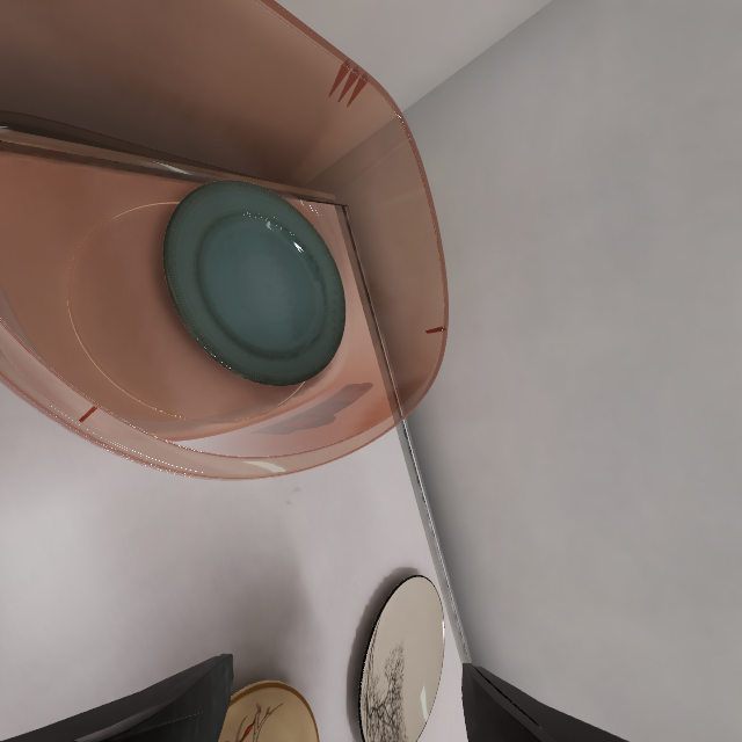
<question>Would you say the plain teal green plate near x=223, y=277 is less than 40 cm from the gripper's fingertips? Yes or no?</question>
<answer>Yes</answer>
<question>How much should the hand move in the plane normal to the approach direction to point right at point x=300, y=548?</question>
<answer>Left 7.6 cm, down 18.2 cm</answer>
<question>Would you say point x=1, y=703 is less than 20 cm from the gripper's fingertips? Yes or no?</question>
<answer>No</answer>
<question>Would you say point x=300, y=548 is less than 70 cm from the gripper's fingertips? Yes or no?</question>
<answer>Yes</answer>
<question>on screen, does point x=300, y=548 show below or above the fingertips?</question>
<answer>Above</answer>
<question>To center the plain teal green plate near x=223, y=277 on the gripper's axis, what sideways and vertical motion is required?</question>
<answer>Left 14.6 cm, up 12.7 cm</answer>
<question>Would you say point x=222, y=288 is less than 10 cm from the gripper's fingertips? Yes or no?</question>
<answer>No</answer>
